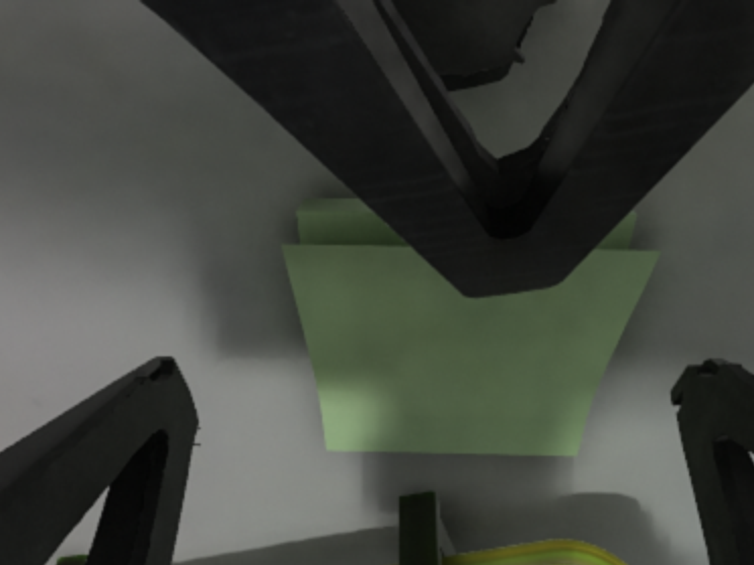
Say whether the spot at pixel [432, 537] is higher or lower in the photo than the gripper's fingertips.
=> Lower.
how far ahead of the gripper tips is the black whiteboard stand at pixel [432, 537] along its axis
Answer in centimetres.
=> 1.4
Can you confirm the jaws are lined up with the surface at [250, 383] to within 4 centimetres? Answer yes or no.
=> No.
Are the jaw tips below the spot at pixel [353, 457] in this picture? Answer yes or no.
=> No.
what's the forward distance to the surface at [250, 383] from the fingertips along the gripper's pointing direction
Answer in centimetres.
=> 4.0
